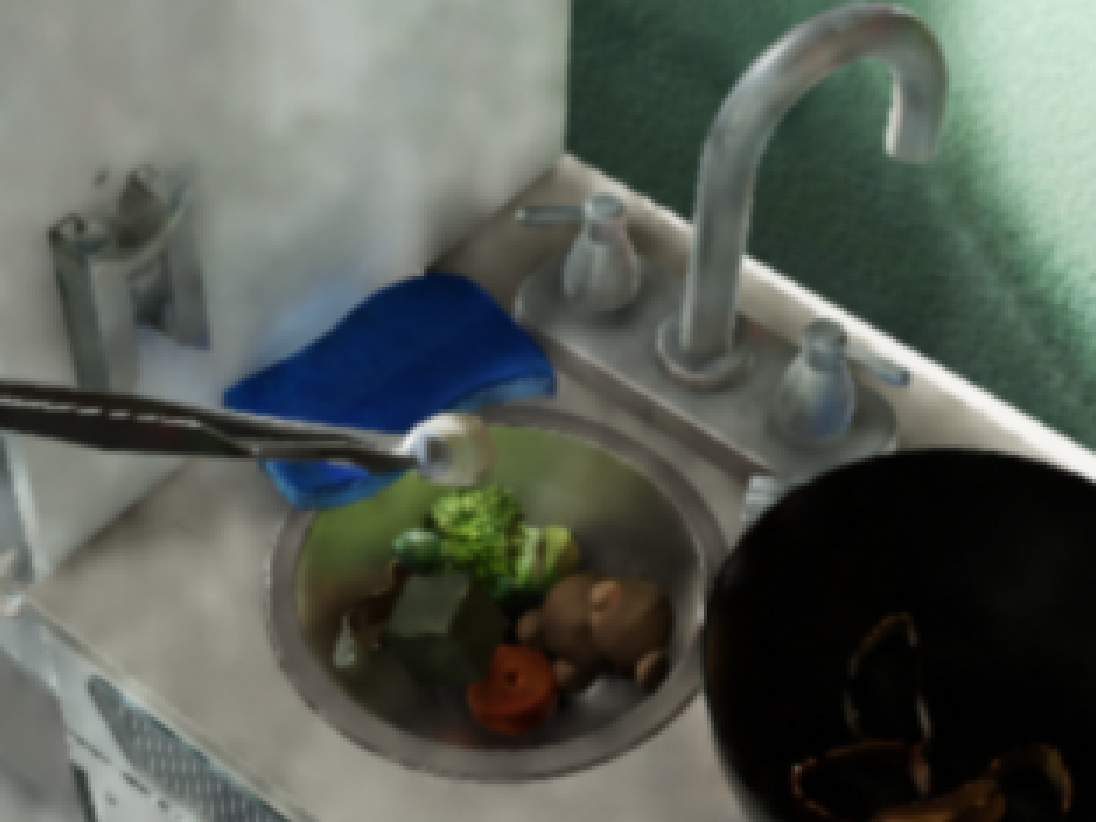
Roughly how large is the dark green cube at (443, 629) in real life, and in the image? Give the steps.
True size ≈ 4.7 cm
Edge pixels: (382, 636), (506, 623)
Apparent size = √((506 − 382)² + (636 − 623)²) = 125 px
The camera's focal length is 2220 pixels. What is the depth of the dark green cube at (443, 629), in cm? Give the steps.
Depth = focal length × true size / apparent size = 2220 × 4.7 / 125 = 83.5 cm
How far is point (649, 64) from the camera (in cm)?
121.5
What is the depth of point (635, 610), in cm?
77.5
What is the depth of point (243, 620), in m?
0.766
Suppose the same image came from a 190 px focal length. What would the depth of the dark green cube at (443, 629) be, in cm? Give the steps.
Depth = focal length × true size / apparent size = 190 × 4.7 / 125 = 7.1 cm
